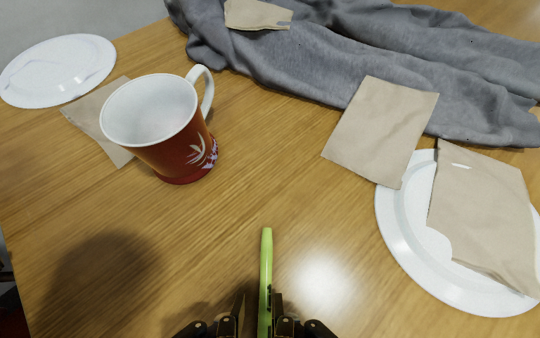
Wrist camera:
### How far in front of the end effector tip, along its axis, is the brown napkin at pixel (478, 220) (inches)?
1.1

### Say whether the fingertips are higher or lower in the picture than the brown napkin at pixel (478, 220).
lower

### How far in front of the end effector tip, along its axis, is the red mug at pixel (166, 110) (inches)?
1.7

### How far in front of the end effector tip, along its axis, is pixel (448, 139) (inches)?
3.0

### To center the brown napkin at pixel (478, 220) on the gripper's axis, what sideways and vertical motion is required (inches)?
right by 9.4; up by 2.8

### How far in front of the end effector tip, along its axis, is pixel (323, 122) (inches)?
3.7

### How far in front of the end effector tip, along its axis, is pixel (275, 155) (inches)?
2.9

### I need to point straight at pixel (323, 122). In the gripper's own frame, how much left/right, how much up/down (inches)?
right by 3.5; up by 8.1

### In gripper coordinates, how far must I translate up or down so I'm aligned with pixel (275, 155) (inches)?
up by 6.0

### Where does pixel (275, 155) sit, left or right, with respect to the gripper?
right

